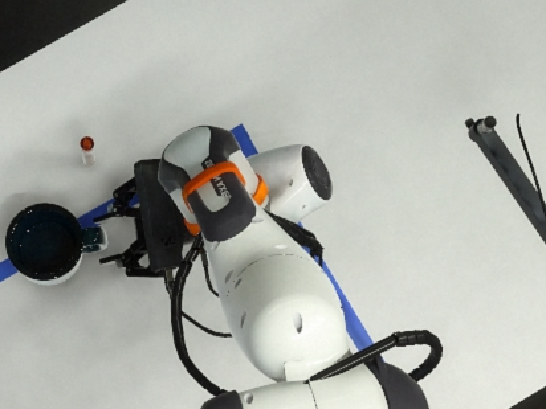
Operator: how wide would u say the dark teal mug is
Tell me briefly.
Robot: For the dark teal mug, the width is 0.11m.
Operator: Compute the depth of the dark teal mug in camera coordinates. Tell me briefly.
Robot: The dark teal mug appears at a camera distance of 1.87m.
